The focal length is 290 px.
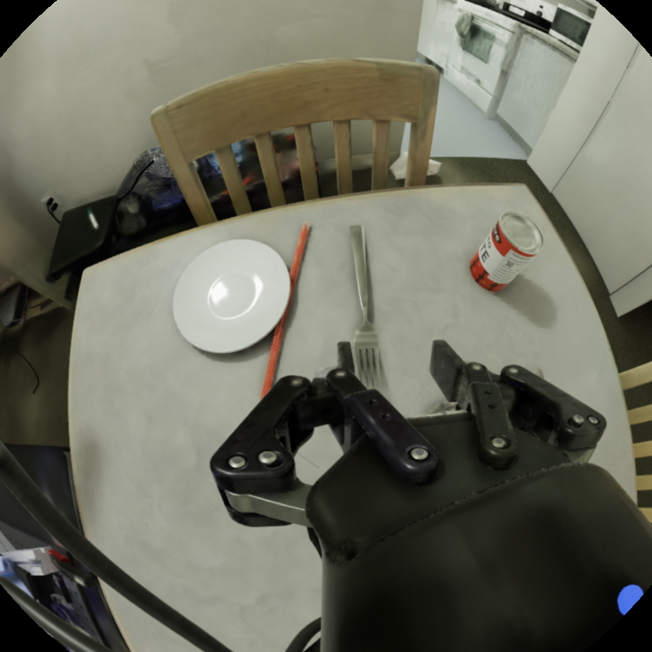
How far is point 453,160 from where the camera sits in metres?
1.417

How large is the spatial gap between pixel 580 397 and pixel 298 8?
128.3 cm

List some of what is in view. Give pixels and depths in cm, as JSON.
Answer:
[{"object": "chair", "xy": [411, 87], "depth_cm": 30.7}, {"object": "fork", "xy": [368, 334], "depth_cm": 28.5}, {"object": "red stick", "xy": [268, 377], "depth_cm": 27.2}, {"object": "white plate", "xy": [229, 300], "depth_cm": 30.3}]

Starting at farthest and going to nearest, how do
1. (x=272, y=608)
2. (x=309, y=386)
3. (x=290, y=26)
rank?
(x=290, y=26), (x=272, y=608), (x=309, y=386)

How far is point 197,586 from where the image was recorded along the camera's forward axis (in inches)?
7.79

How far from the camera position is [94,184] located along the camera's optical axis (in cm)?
97.9

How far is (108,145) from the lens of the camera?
835 millimetres

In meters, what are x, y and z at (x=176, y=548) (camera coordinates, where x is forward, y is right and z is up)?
(0.214, -0.158, -0.237)

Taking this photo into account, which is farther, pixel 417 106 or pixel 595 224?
pixel 595 224

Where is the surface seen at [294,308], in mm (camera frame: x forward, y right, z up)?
(301, -33, 18)

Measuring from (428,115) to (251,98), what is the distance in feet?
0.870

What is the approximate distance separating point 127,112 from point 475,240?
1.314 metres

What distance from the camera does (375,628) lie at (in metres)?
0.024

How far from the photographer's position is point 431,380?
26.9 centimetres

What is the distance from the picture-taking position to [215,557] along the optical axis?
8.37 inches

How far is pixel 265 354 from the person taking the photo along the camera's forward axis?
28.5 centimetres

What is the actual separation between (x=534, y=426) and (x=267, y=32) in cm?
123.9

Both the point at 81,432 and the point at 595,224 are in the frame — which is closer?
the point at 81,432
